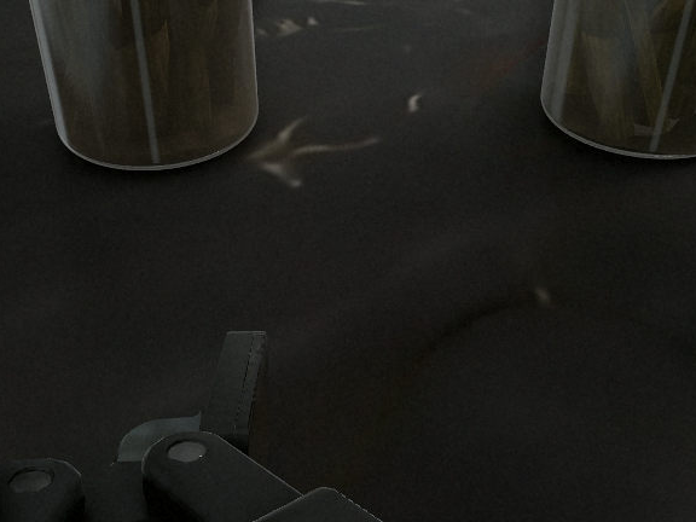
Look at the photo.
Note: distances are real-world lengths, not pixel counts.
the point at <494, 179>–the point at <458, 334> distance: 3 inches
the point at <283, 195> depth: 12 inches
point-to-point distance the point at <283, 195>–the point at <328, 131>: 2 inches
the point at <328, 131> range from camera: 14 inches
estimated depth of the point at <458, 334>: 10 inches
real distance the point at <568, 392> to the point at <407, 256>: 3 inches
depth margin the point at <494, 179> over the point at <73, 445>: 4 inches
